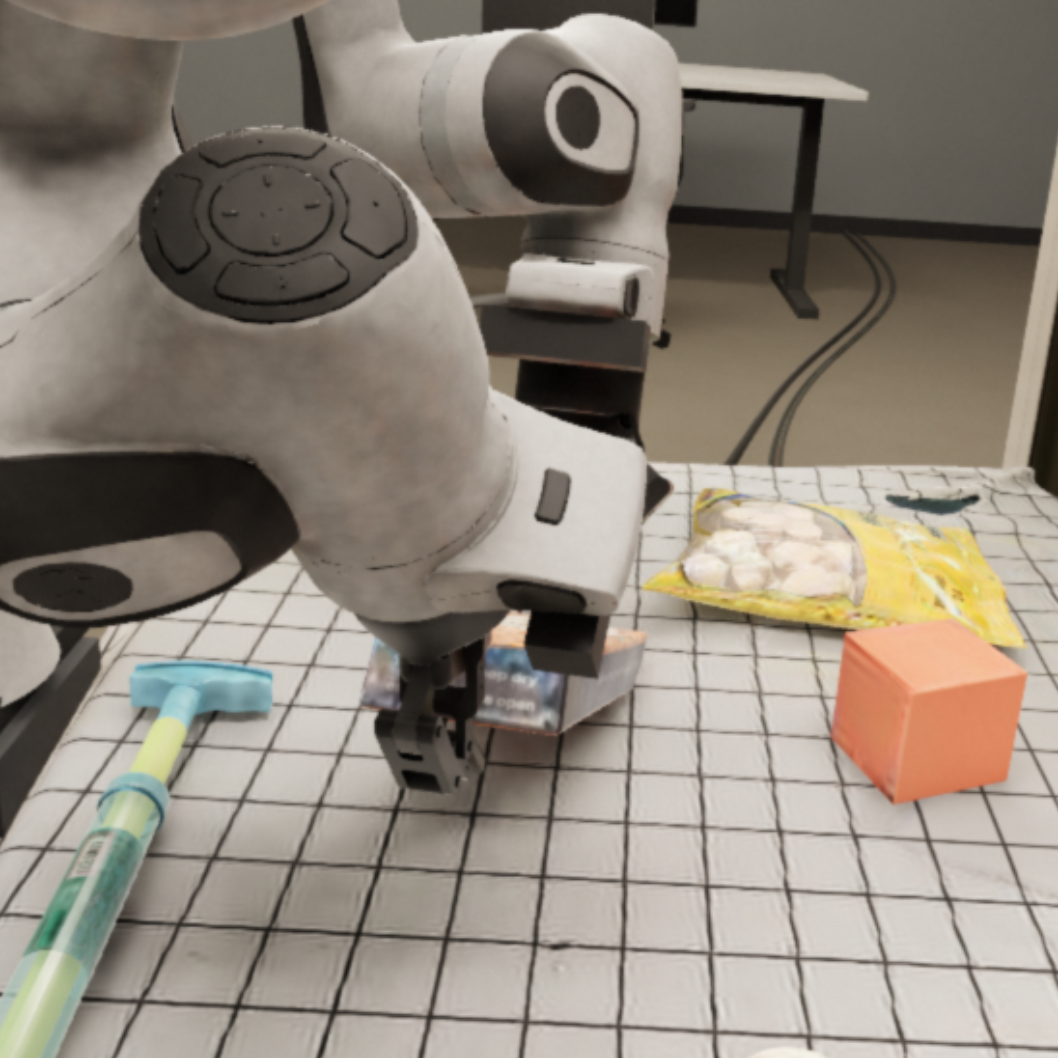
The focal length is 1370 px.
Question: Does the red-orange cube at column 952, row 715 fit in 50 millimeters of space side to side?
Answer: No.

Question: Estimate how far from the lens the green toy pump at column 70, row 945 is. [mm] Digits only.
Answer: 528

